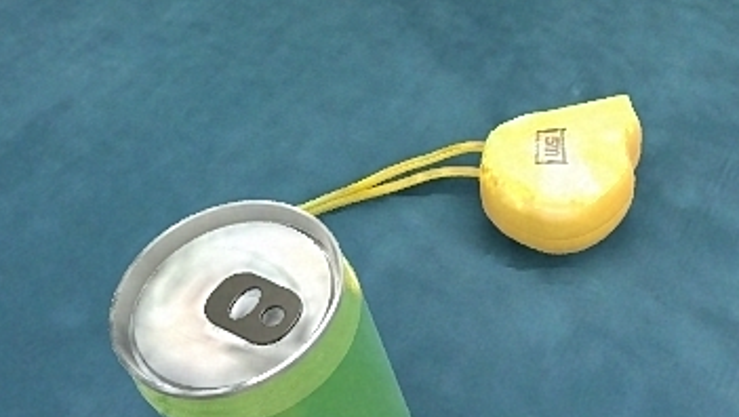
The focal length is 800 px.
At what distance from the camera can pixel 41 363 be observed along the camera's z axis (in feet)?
1.278

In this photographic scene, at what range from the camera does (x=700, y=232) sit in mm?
356

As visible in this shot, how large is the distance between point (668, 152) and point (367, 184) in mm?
154

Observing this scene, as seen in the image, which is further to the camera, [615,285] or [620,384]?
[615,285]

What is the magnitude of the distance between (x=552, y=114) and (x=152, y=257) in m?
0.218

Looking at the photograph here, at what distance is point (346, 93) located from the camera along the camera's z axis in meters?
0.467

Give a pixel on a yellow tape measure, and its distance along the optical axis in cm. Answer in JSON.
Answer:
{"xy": [573, 201], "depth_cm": 33.8}

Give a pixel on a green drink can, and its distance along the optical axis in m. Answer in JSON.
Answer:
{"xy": [230, 350], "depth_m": 0.197}

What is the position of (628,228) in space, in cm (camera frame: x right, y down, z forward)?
(12.3, 1.0, 36.6)

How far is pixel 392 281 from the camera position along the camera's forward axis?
1.235ft

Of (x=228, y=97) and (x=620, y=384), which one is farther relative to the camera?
(x=228, y=97)

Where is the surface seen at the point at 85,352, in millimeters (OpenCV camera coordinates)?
(-123, 65, 388)

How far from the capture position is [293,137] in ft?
1.482

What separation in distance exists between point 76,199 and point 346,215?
14.5 cm

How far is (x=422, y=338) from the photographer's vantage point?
13.91 inches

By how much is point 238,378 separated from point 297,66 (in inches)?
12.73

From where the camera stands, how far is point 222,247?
0.218 meters

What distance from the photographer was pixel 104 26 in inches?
21.72
